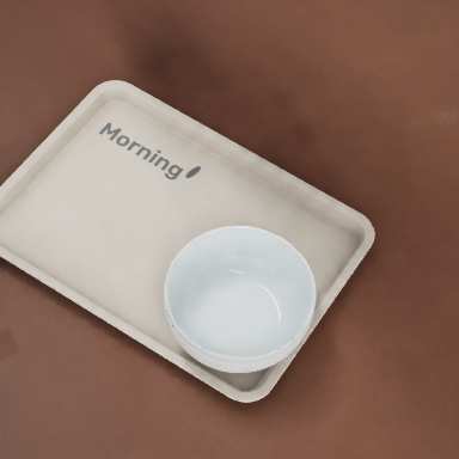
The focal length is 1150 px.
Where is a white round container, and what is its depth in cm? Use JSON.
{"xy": [230, 320], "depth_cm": 94.5}
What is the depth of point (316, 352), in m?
0.96
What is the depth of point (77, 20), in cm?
112.4
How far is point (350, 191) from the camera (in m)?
1.05
